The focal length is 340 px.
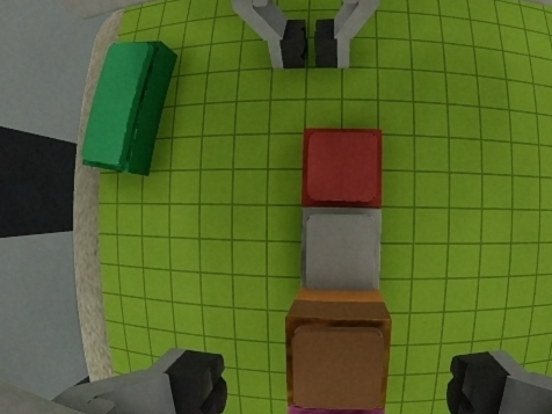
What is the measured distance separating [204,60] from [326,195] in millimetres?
93

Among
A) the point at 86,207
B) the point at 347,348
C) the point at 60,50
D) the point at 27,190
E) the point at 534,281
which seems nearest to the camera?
the point at 347,348

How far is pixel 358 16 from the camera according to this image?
0.374ft

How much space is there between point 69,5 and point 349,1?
0.368 feet

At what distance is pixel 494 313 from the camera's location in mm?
133

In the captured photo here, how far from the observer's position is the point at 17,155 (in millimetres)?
379

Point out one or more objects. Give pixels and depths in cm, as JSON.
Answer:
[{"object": "small red toy brick", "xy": [331, 153], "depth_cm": 13.0}, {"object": "grey toy brick", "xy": [347, 254], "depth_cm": 12.8}, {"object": "brown toy brick", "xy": [335, 340], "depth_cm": 9.1}]

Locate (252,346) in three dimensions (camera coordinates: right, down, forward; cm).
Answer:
(-1.3, 6.6, 15.5)

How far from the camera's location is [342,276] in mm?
128

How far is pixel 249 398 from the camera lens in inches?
6.15

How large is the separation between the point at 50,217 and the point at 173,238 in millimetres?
412

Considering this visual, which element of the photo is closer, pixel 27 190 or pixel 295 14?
pixel 295 14

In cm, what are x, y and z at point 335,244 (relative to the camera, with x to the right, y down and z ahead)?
(2.3, 1.4, 12.9)

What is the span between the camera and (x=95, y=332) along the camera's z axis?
184 millimetres

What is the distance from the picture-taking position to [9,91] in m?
1.174

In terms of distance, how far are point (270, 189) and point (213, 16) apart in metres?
0.096

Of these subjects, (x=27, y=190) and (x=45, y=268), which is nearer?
(x=27, y=190)

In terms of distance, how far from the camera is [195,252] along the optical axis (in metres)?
0.160
